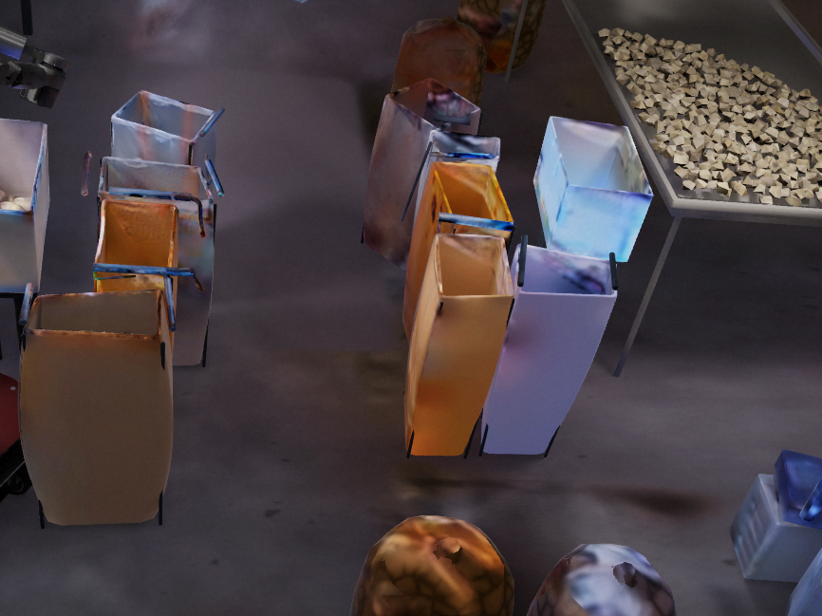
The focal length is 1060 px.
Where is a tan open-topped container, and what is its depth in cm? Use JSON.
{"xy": [110, 423], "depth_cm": 250.1}
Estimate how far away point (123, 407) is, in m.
2.48
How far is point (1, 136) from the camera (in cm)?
274.5
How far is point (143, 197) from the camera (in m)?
2.82
